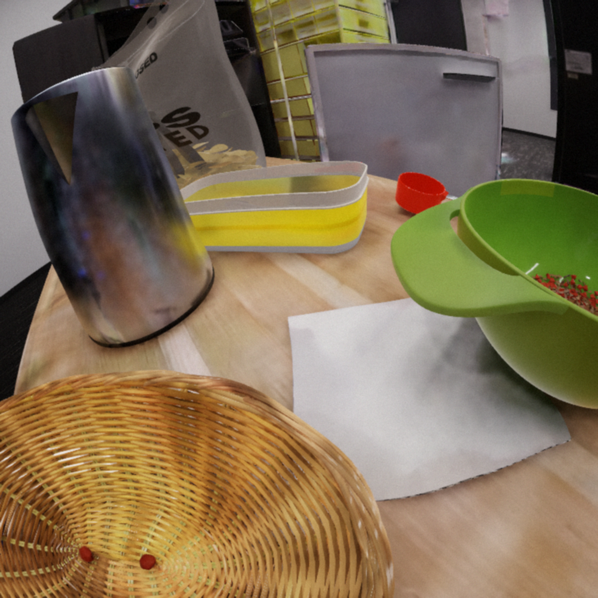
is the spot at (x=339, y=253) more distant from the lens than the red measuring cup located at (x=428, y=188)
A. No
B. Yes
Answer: A.
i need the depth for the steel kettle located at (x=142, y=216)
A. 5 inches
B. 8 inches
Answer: B.
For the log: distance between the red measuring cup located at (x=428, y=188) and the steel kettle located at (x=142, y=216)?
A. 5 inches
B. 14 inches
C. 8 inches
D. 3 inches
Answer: B.
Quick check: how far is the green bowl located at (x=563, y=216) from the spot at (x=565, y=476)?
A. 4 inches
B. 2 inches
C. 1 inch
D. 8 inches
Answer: D.
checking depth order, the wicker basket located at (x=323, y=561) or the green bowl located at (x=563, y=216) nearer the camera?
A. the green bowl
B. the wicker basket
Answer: B.
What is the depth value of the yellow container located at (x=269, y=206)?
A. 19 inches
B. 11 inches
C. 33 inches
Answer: B.
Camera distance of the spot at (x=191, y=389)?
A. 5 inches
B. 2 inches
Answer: A.
